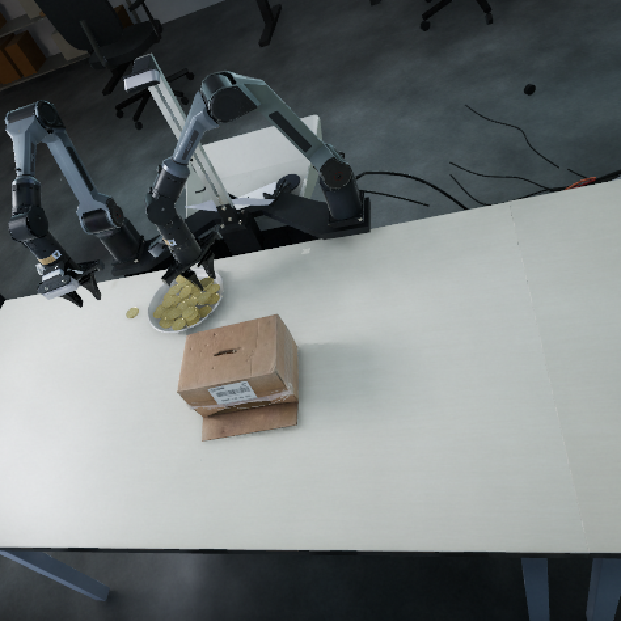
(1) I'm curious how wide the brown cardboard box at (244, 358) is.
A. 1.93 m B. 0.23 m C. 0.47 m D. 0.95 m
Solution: B
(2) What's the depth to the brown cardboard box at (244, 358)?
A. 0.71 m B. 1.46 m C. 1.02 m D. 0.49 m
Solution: C
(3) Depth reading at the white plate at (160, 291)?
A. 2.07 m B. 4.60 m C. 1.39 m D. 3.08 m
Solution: C
